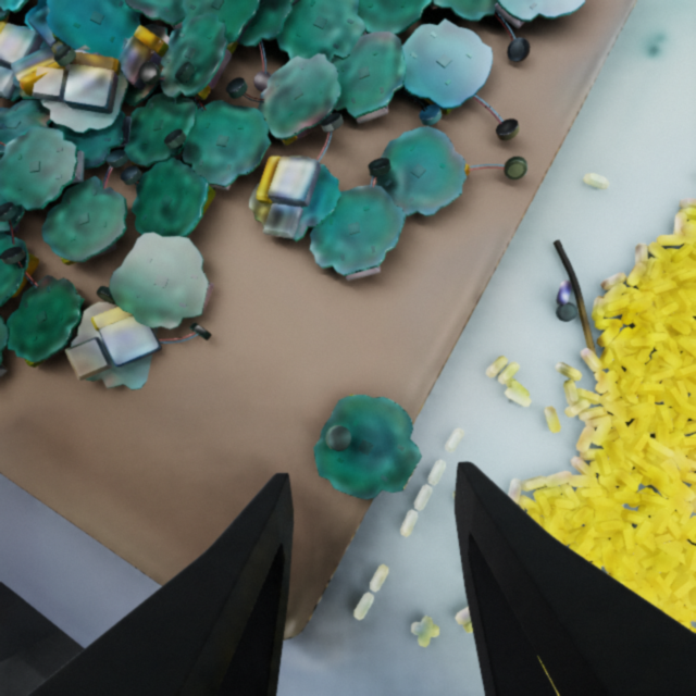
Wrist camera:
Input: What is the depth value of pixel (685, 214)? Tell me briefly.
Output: Pixel (685, 214) lies at roughly 6.1 inches from the camera.
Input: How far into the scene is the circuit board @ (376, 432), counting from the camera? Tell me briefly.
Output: From where the picture was taken, the circuit board @ (376, 432) is about 4.9 inches away.
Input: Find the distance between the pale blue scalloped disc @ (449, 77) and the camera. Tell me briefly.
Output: The depth of the pale blue scalloped disc @ (449, 77) is 5.6 inches.
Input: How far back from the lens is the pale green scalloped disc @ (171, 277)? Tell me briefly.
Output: The pale green scalloped disc @ (171, 277) has a depth from the camera of 5.4 inches.
